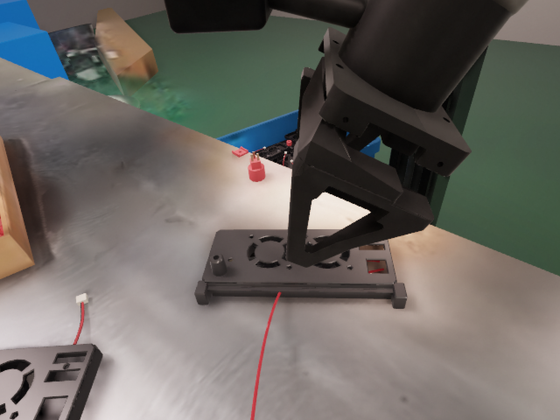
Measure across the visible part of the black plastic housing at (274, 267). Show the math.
Actual size: about 13.2 cm
Opposite edges: (205, 266), (394, 270)
Size in the image = sqrt((394 - 205)^2 + (270 - 266)^2) = 189 px
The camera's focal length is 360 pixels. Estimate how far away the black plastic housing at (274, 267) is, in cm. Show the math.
Depth = focal length * actual size / size in the image = 360 * 13.2 / 189 = 25.1 cm
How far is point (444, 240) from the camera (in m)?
0.29
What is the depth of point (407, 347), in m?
0.22
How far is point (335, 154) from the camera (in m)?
0.14
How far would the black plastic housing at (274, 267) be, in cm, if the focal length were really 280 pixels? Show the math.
Depth = focal length * actual size / size in the image = 280 * 13.2 / 189 = 19.6 cm
